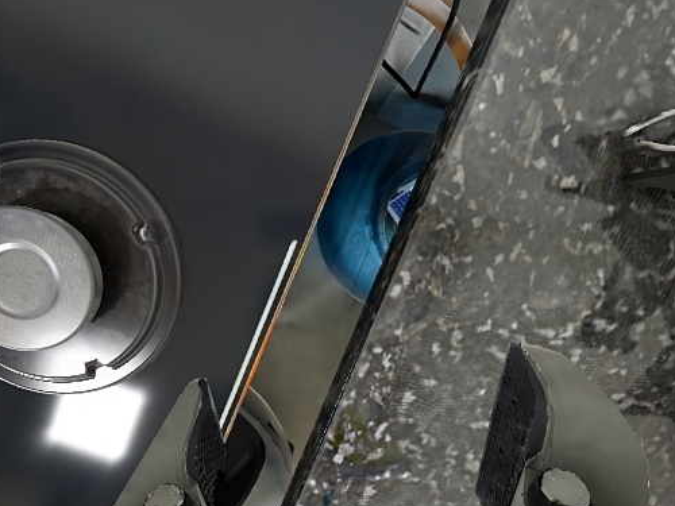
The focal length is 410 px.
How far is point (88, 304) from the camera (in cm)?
21.2
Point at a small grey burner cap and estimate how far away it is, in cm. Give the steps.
Position in the image: (26, 288)
Edges: (20, 206), (20, 350)
Apparent span = 350 - 206 = 144 px
Real span: about 7.5 cm
Distance from the camera = focal length * real span / apparent span = 410 * 7.5 / 144 = 21.4 cm
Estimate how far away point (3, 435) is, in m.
0.258
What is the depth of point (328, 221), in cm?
76.9
